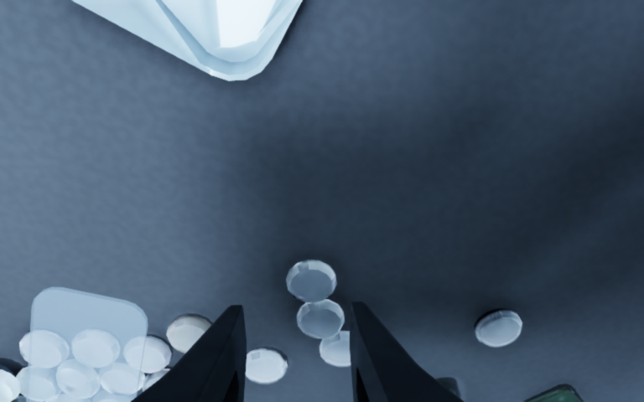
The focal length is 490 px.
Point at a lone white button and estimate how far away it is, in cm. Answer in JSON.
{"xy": [498, 330], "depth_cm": 14.0}
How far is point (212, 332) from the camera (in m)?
0.10
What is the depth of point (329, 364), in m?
0.15
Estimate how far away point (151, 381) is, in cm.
14.8
